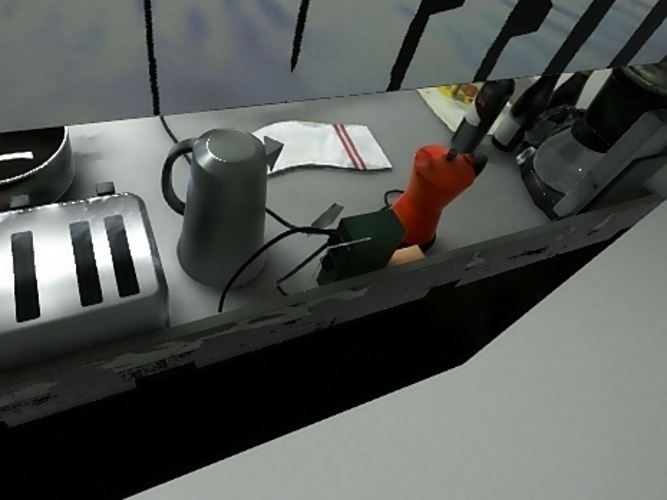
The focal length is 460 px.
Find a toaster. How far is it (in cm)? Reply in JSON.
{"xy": [114, 287], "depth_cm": 59.6}
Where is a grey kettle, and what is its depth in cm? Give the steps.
Location: (210, 239)
Edge pixels: (163, 196), (265, 215)
Apparent size = √((265 - 163)² + (215 - 196)²) = 104 px
Actual size ≈ 17.9 cm
Depth = focal length · actual size / apparent size = 460 · 17.9 / 104 = 79.2 cm
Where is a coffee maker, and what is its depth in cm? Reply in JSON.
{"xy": [639, 156], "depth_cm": 89.9}
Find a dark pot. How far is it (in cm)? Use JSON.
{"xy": [62, 171], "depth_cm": 83.8}
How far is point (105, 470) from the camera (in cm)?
114.1
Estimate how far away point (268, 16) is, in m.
0.456
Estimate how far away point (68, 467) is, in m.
1.004
